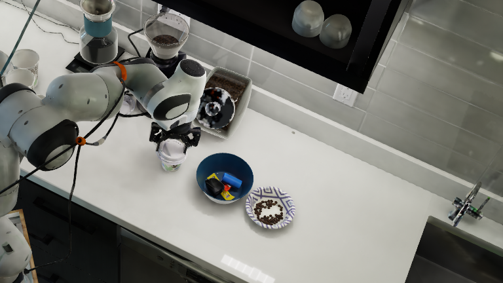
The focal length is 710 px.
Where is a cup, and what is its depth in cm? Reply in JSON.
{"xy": [309, 23], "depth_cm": 167.5}
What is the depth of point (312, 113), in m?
2.309
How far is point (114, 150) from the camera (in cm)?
222.5
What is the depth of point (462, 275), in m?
2.402
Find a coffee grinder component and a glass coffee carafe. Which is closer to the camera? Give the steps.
Coffee grinder component: at (173, 34), depth ≈ 209.0 cm
Glass coffee carafe: at (91, 35), depth ≈ 231.7 cm
Depths: 209.0 < 231.7
Closer to the camera: coffee grinder component
